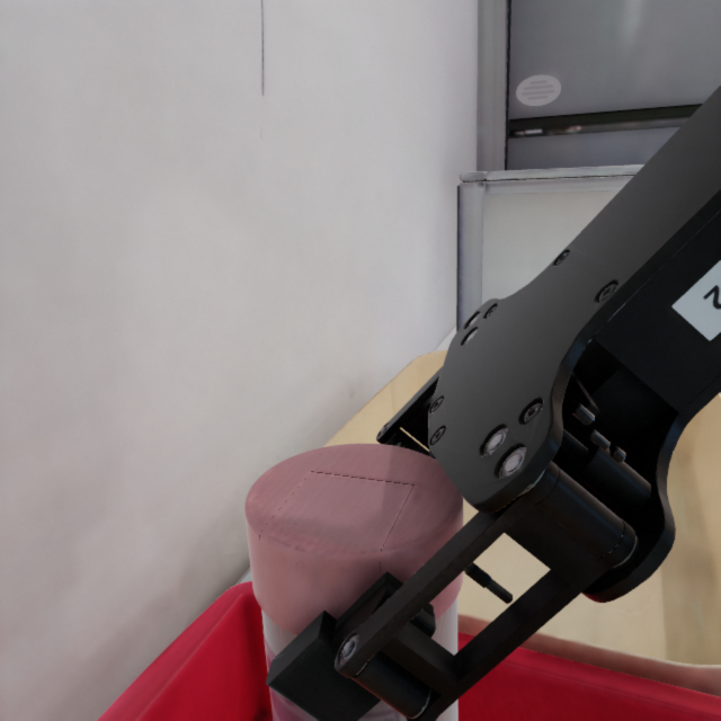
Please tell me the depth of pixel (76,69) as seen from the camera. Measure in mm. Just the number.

251

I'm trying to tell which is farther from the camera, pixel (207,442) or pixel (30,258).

pixel (207,442)

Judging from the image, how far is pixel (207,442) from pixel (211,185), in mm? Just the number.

149

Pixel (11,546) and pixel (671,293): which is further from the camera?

pixel (11,546)

